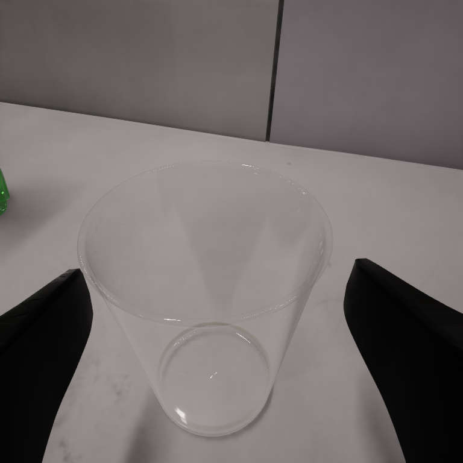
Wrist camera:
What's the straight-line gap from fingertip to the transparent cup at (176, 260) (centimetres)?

4.0 centimeters

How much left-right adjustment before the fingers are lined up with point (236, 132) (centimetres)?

2.2 centimeters to the right

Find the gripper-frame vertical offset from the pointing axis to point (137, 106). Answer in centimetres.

2.7 centimeters up

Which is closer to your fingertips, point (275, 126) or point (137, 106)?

point (275, 126)

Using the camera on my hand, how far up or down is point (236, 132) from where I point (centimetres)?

0.5 centimeters up

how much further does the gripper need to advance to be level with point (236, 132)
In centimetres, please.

27.0 centimeters

